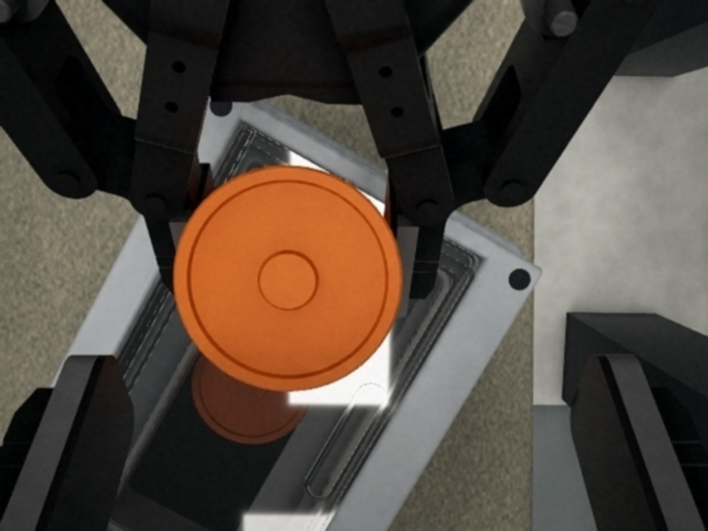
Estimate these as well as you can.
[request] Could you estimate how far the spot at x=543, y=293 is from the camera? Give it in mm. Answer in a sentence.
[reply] The spot at x=543, y=293 sits about 1079 millimetres away.
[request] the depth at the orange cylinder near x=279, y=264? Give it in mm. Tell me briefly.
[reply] 145 millimetres.
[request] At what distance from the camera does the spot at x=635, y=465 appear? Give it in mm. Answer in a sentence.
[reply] The spot at x=635, y=465 sits about 101 millimetres away.
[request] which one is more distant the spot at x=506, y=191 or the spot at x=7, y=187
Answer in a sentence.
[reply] I think the spot at x=7, y=187.
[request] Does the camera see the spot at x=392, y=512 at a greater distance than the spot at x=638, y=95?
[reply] no
